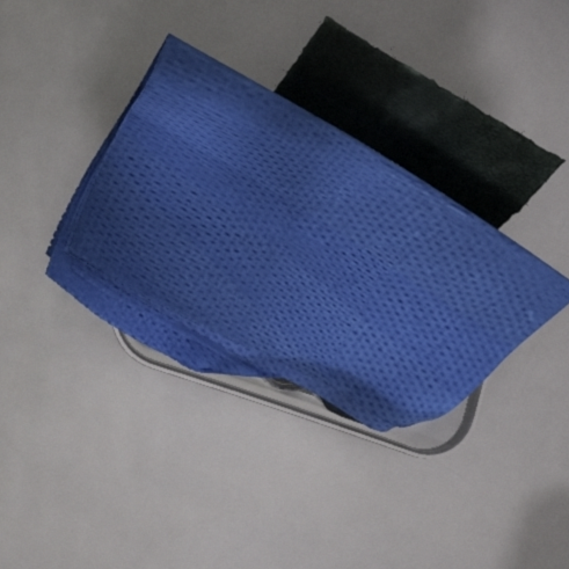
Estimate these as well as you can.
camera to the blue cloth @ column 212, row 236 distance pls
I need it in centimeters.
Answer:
around 32.1 centimeters
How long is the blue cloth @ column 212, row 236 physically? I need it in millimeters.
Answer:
around 196 millimeters
